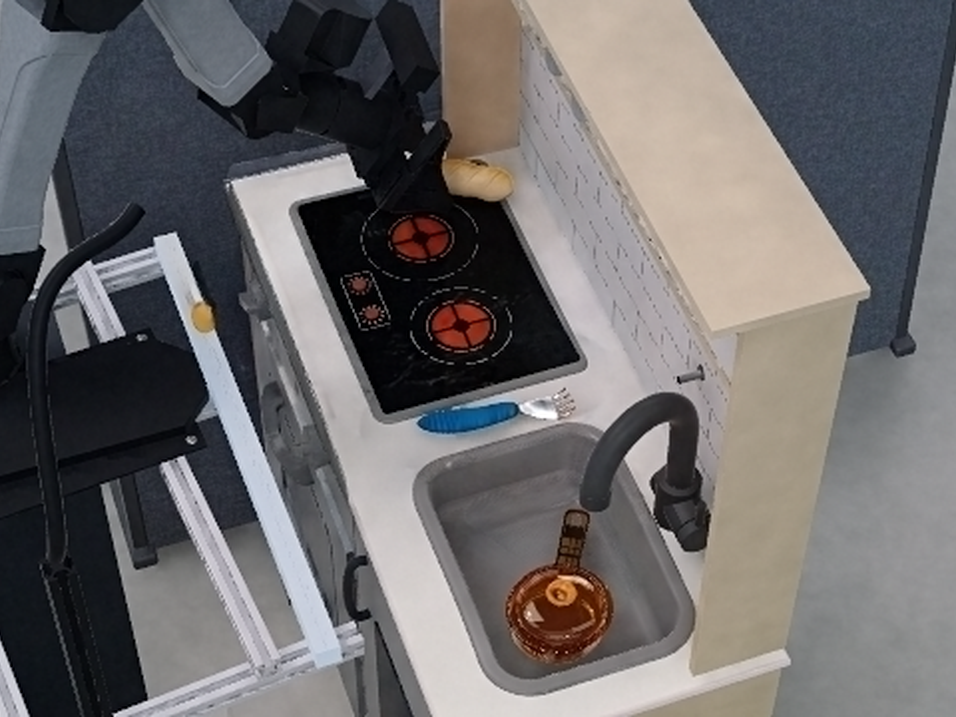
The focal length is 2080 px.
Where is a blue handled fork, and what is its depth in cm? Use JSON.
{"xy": [461, 415], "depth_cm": 177.1}
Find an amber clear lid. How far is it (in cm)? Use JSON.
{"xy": [542, 606], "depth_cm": 169.1}
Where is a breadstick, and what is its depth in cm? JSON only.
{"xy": [486, 190], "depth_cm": 193.9}
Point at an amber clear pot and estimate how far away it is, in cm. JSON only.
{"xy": [578, 534], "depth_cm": 175.6}
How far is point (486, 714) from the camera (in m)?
1.60
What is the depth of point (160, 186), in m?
2.13
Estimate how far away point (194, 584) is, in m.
2.48
